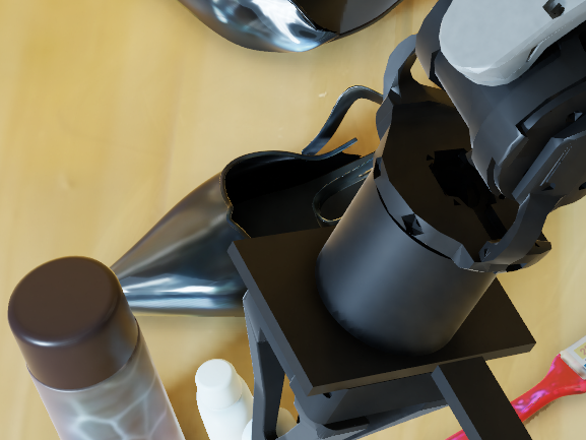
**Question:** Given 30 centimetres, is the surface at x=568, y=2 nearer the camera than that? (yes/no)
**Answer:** No

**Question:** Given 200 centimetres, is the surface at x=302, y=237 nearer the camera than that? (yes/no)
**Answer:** Yes

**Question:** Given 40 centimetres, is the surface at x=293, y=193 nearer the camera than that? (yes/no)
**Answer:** No

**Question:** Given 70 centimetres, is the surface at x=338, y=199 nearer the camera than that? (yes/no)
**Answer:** No

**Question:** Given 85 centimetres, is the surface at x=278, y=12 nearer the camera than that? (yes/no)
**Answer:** No

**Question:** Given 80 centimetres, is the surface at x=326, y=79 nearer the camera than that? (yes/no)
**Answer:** No

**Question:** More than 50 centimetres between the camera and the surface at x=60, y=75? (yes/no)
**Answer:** Yes

